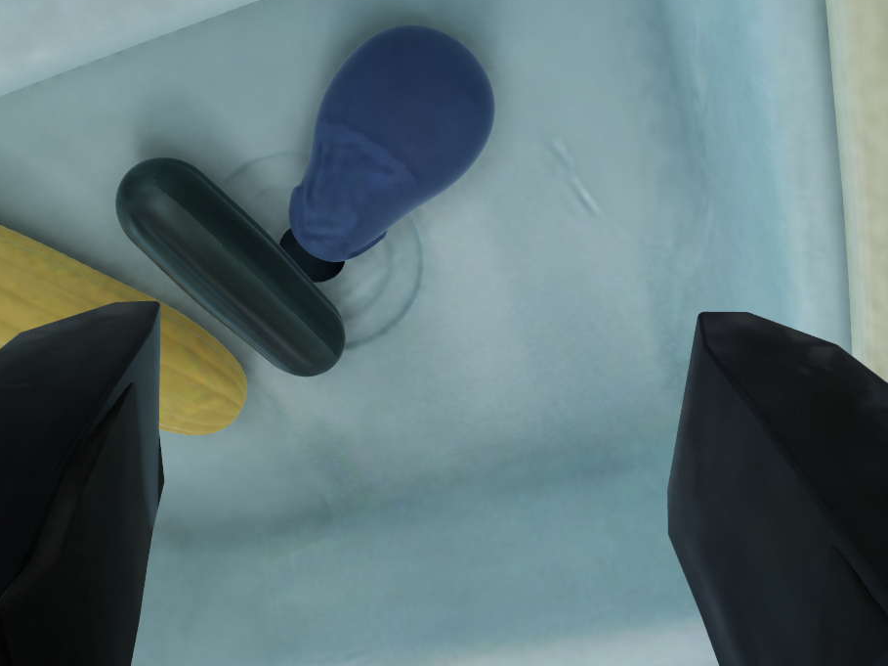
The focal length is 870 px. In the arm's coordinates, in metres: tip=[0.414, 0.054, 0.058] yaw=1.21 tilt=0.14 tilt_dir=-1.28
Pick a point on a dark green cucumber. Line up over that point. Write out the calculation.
Dark green cucumber: pixel (190, 246)
Going straight down, the gripper lands at: (468, 26)
Error right in the picture ≈ -0.061 m
Error up in the picture ≈ -0.045 m
Picture right, in the arm's axes = (cos(yaw), sin(yaw)) = (cos(1.21), sin(1.21)) = (0.353, 0.936)
Picture up, in the arm's axes = (-sin(yaw), cos(yaw)) = (-0.936, 0.353)
Move = error right · picture right + error up · picture up = -0.061 · (0.353, 0.936) + (-0.045) · (-0.936, 0.353) = (0.021, -0.073) m
Target = tip + move = (0.414, 0.054) + (0.021, -0.073) = (0.435, -0.019) m
Length of the move = √(0.021² + (-0.073)²) = 0.076 m
Lined up already (within 0.02 m)? 0.076 ≥ 0.02, so no
